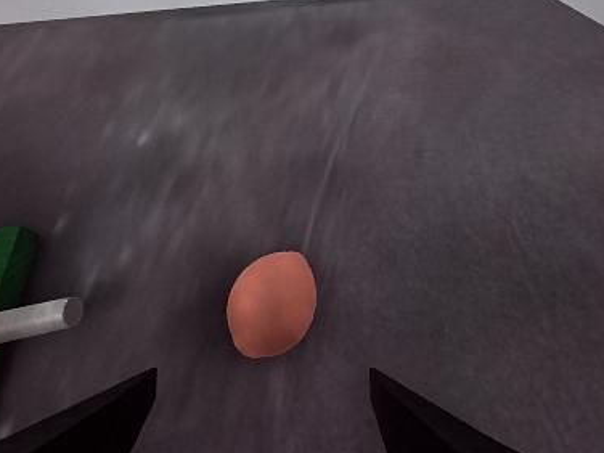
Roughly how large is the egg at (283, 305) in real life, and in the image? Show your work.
Actual span: about 4.2 cm
Edges: (228, 305), (316, 305)
Span in the image = 316 - 228 = 88 px
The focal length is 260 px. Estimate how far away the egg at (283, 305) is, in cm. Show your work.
Depth = focal length * actual span / span in the image = 260 * 4.2 / 88 = 12.4 cm
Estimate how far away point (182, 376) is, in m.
0.133
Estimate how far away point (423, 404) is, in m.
0.065
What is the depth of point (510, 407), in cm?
12.7
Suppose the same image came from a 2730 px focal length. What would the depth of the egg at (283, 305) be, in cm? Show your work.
Depth = focal length * actual span / span in the image = 2730 * 4.2 / 88 = 130.3 cm
